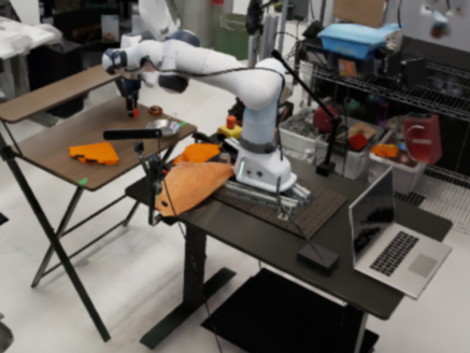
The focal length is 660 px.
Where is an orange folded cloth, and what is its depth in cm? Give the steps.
Position in the image: (76, 153)
Edge pixels: (73, 158), (115, 152)
Size in the image = sqrt((115 - 73)**2 + (158 - 152)**2) = 42 px
Actual size ~ 15.7 cm
Distance from the camera = focal length * actual size / size in the image = 660 * 15.7 / 42 = 246.7 cm
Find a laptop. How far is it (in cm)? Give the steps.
Position in the image: (371, 221)
Edge pixels: (358, 198), (424, 289)
Size in the image = sqrt((424 - 358)**2 + (289 - 198)**2) = 112 px
Actual size ~ 33.5 cm
Distance from the camera = focal length * actual size / size in the image = 660 * 33.5 / 112 = 197.4 cm
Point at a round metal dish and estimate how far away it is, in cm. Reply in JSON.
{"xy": [171, 125], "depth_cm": 275.6}
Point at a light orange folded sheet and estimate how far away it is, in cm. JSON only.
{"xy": [187, 192], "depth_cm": 219.6}
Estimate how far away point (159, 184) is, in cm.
212.0
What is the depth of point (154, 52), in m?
2.231
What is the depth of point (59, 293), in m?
2.887
